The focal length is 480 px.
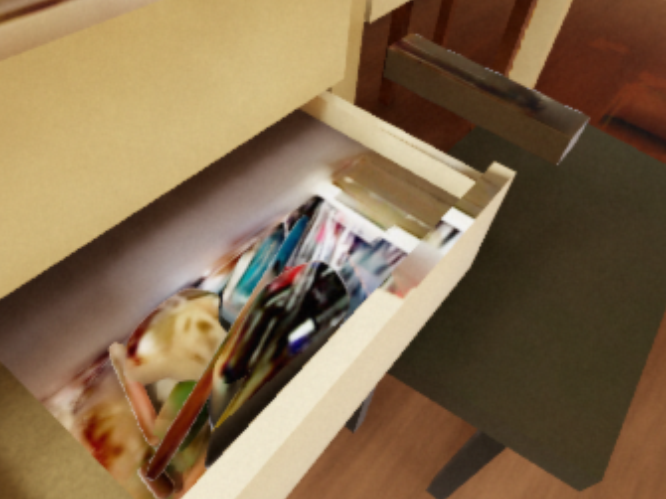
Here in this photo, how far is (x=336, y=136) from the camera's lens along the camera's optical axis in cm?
41.5

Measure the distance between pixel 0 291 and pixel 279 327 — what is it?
142mm

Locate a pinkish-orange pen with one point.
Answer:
(136, 390)

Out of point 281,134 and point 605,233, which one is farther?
point 605,233

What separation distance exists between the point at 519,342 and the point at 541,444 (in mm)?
101

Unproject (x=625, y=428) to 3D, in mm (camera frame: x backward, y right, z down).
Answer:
(-839, 539, 331)

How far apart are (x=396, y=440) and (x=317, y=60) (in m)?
0.655

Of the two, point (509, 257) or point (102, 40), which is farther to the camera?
point (509, 257)

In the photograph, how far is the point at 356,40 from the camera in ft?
1.353

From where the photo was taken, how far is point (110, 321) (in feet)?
0.940

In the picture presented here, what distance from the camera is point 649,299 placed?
20.35 inches

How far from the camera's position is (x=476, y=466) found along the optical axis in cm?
58.9

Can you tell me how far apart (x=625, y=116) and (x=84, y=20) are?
5.509 feet

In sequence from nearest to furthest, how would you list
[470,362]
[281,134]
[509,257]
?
[281,134] < [470,362] < [509,257]

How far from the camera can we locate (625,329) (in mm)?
489

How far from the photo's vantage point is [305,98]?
374 millimetres

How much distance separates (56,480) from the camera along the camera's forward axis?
0.229 meters

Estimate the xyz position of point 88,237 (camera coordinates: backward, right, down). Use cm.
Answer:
(-27.4, -13.7, -0.5)
